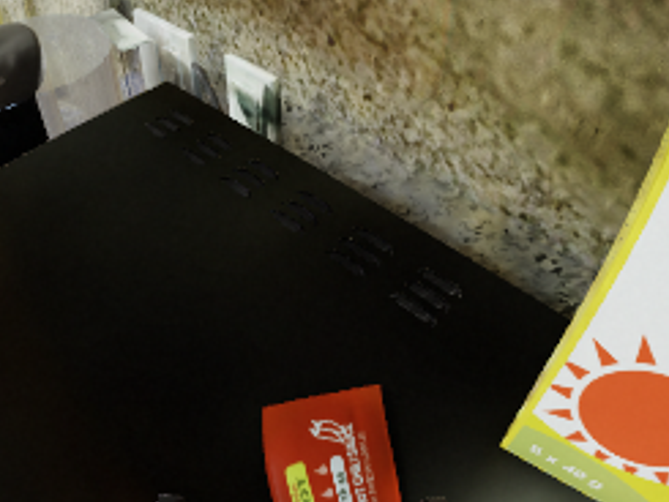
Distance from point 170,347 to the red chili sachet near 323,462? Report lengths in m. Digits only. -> 0.086
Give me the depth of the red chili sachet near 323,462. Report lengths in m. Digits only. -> 0.195
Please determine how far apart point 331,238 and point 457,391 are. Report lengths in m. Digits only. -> 0.102
